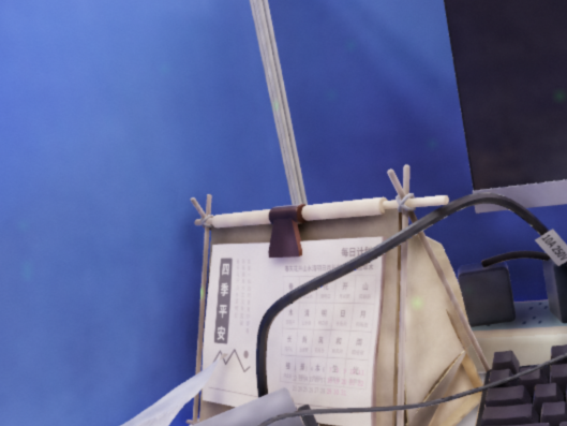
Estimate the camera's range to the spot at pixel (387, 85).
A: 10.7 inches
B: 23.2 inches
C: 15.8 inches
B
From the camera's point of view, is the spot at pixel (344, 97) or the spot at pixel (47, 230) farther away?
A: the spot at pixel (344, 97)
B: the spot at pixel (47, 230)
A
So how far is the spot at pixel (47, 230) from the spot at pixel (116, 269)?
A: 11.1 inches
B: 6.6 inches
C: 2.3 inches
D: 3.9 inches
C
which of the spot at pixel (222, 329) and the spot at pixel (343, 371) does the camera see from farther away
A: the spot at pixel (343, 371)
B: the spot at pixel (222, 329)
B
